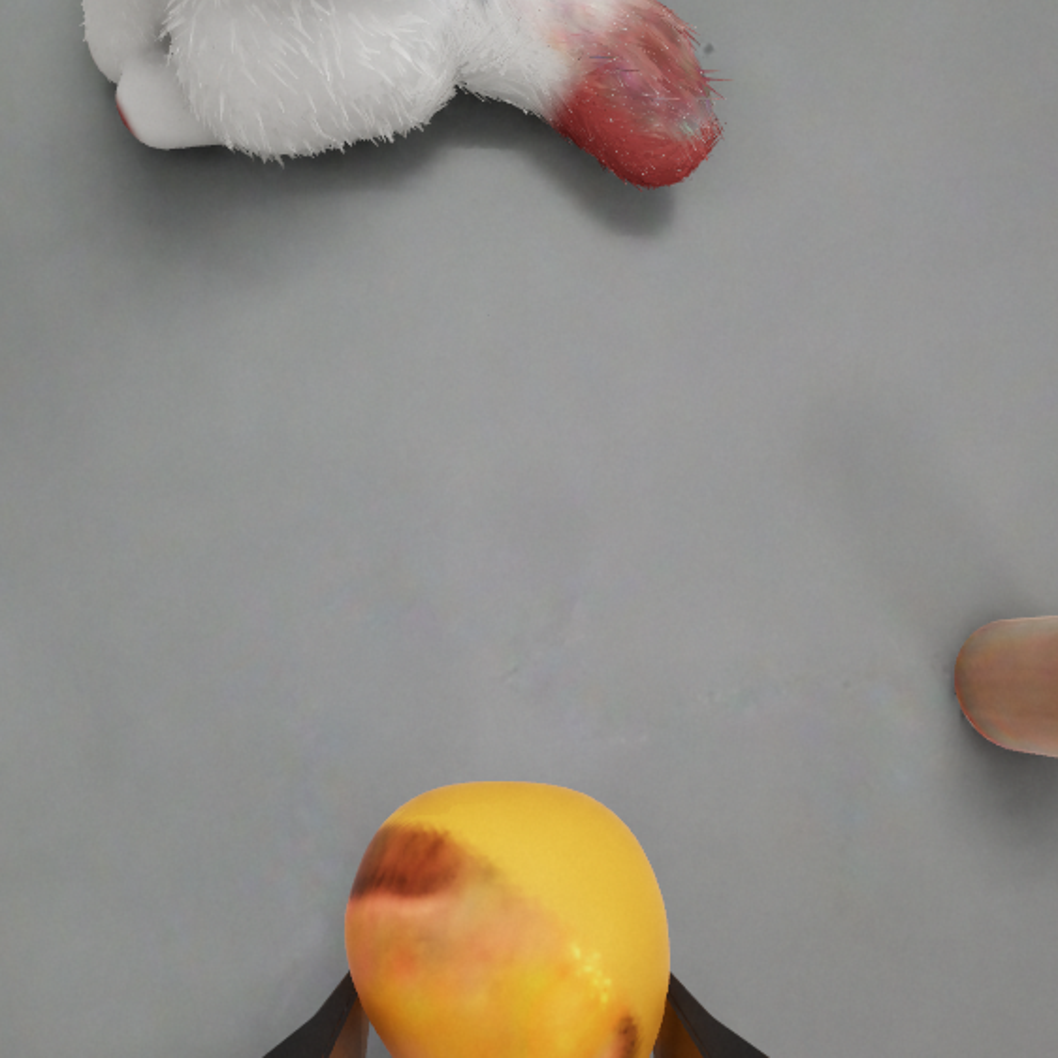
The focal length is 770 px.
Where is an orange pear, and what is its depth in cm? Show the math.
Position in the image: (546, 912)
Edges: (344, 919), (666, 919)
Apparent span = 666 − 344 = 322 px
Physical span ≈ 6.5 cm
Distance = focal length × physical span ÷ apparent span = 770 × 6.5 ÷ 322 = 15.5 cm
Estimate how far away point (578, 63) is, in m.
0.251
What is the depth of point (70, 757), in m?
0.247
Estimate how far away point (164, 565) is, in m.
0.260
